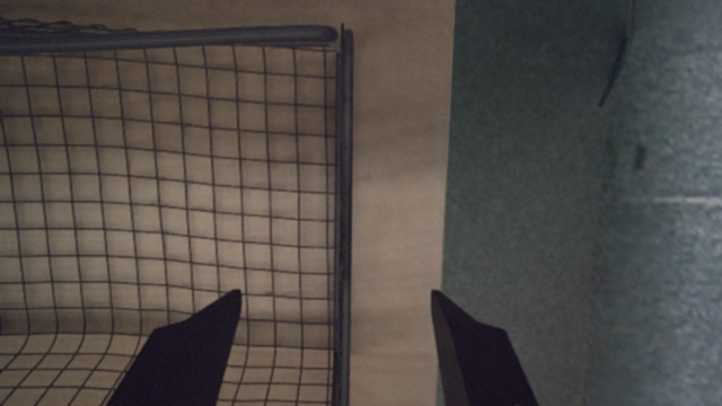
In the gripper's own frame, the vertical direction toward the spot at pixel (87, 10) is up.
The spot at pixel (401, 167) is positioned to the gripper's right.
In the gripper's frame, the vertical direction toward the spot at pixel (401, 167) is up.
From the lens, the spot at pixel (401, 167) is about 24.8 cm away.
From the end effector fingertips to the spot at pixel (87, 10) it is 17.1 cm.
